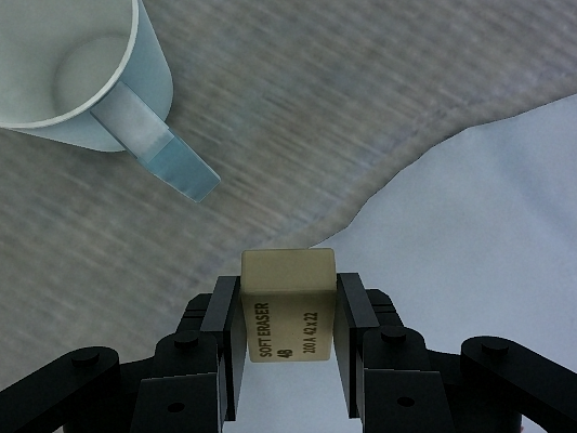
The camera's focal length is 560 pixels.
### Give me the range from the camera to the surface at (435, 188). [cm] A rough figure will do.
29 centimeters

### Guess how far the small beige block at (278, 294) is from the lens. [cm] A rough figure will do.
14 centimeters

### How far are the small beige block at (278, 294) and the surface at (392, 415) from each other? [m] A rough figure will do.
0.07 meters

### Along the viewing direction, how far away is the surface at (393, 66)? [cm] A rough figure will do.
30 centimeters

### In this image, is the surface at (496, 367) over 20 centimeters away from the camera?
no

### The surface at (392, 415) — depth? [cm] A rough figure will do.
8 centimeters

